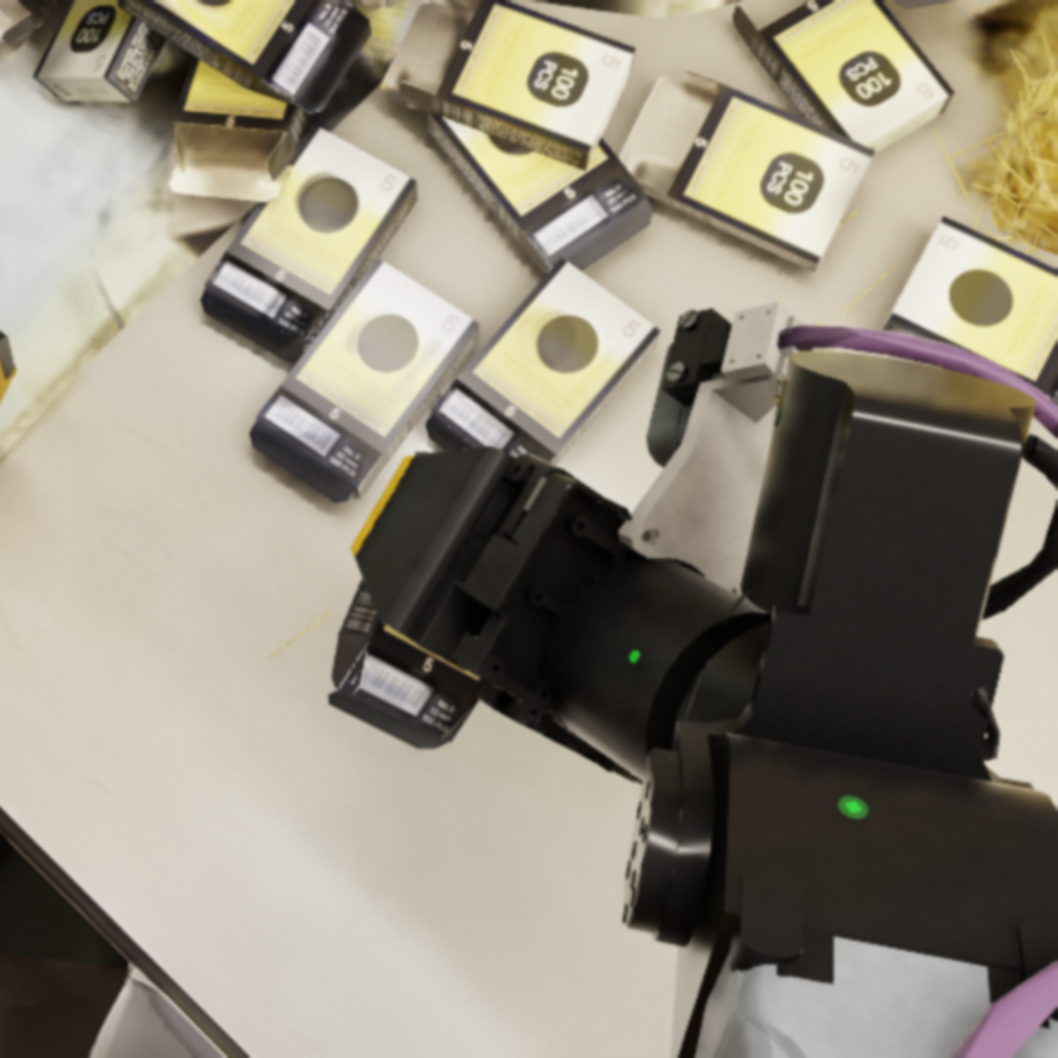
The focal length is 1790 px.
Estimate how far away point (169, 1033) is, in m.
0.70
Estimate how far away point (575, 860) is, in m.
0.67
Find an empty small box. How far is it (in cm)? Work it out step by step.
Location: (443, 56)
Edges: (486, 133), (530, 9)
Apparent span = sqrt((530 - 486)**2 + (133 - 9)**2) = 132 px
Physical span ~ 5.3 cm
Depth = focal length * physical span / apparent span = 1790 * 5.3 / 132 = 71.9 cm
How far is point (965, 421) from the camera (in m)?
0.38
